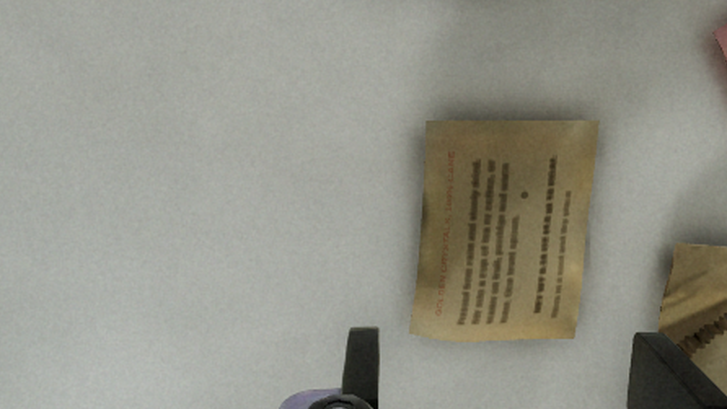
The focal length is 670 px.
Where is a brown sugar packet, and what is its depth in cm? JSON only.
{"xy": [481, 279], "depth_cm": 18.4}
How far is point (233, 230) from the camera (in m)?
0.187
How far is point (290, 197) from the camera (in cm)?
18.6
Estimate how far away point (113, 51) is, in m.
0.176
